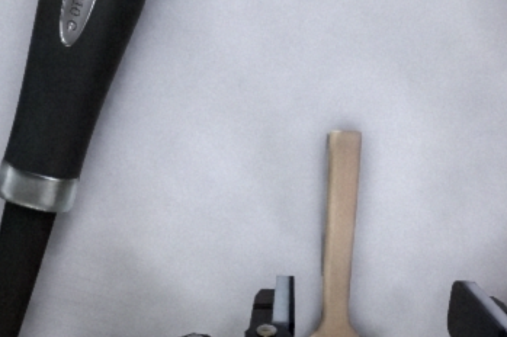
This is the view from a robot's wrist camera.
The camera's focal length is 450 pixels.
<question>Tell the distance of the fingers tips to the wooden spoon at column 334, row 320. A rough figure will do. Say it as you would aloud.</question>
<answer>three centimetres</answer>
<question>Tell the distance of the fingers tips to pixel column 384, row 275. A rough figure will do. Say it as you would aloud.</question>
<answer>three centimetres</answer>
